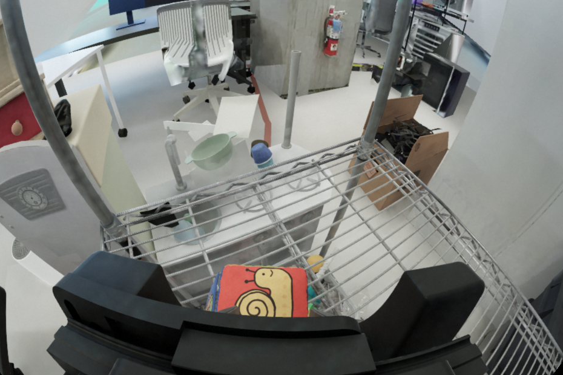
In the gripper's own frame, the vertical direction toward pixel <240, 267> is down.
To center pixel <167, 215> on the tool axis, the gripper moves 17.8cm to the left and 4.8cm down.
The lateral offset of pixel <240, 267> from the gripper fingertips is 3.2cm to the left.
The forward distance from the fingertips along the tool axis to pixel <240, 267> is 6.7cm.
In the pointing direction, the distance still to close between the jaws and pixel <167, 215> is 22.1cm.
